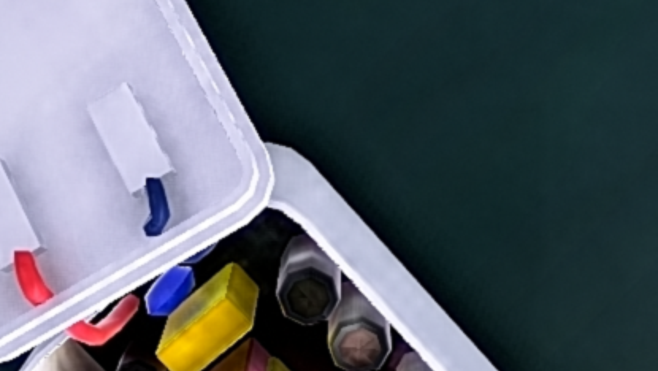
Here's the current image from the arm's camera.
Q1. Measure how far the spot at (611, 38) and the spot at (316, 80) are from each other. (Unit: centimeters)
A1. It's about 3.1 centimeters.

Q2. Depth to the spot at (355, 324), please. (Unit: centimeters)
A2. It's about 13.9 centimeters away.

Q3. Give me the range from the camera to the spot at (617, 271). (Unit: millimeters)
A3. Roughly 157 millimeters from the viewpoint.

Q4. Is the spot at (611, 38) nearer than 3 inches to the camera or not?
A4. No

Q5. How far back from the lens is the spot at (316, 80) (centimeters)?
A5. About 15.1 centimeters from the camera.

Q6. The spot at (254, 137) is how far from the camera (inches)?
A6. About 4.8 inches from the camera.

